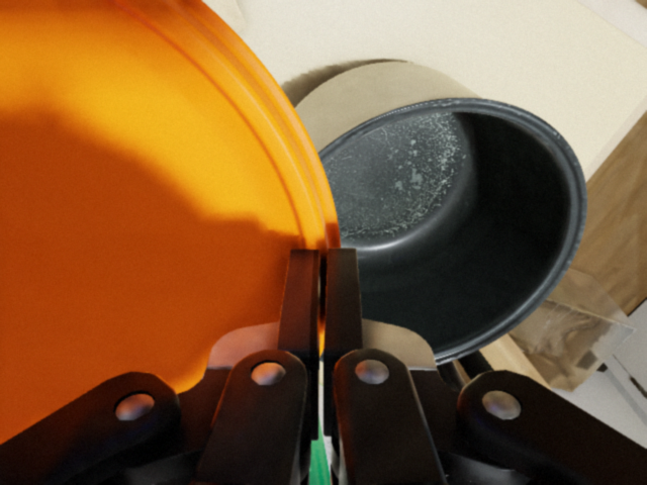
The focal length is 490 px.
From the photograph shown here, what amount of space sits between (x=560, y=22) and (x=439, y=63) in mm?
107

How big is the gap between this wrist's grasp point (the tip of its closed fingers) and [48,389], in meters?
0.083

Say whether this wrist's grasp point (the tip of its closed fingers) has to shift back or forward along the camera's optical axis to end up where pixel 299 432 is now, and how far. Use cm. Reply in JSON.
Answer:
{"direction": "back", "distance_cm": 5.2}

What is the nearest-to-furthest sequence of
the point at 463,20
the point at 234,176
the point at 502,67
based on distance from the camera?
the point at 234,176 < the point at 463,20 < the point at 502,67

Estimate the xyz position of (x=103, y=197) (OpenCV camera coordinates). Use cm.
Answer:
(-4.8, -1.0, 10.7)

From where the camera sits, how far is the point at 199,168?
0.342ft

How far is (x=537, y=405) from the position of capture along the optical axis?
6.6 centimetres

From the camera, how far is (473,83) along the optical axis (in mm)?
430

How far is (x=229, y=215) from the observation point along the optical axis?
110 millimetres

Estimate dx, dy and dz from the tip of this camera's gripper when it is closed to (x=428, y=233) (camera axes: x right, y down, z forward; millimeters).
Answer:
(111, -19, 392)

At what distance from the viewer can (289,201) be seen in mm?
106

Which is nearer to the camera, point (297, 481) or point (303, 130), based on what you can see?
point (297, 481)

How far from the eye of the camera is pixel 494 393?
6.8cm

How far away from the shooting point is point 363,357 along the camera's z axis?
2.97 inches

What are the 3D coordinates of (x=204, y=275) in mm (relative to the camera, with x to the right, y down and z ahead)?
(-29, 8, 117)

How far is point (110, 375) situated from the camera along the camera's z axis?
0.432 ft

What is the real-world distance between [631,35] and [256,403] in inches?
19.77

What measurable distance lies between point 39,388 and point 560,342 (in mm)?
1919

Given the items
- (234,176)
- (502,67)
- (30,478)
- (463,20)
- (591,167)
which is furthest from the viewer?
(591,167)

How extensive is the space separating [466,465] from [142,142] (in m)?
0.084

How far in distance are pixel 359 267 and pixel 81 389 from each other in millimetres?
387

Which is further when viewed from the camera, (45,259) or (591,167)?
(591,167)

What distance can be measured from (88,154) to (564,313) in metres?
1.731

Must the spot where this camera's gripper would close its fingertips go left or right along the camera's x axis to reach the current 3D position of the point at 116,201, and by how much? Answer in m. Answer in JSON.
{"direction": "left", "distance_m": 0.045}

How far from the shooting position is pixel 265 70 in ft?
0.325

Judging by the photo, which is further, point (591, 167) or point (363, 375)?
point (591, 167)

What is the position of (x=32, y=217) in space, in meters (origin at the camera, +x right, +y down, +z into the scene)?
(-0.065, -0.006, 0.109)
